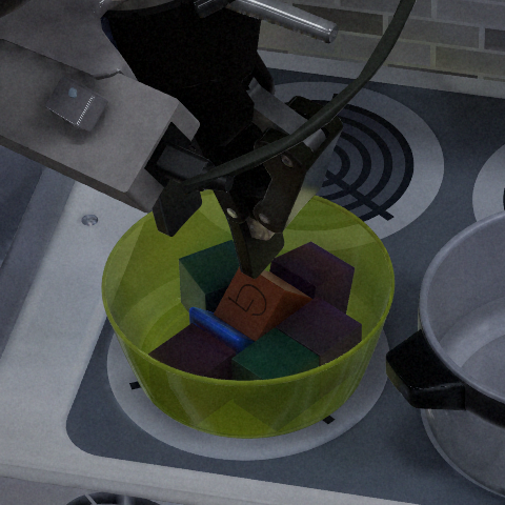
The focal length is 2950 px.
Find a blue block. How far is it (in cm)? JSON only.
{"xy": [213, 327], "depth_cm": 119.7}
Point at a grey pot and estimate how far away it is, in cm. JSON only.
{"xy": [499, 370], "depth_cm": 122.5}
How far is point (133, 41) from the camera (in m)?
1.036
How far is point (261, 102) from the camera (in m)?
1.079
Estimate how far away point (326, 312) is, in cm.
121.1
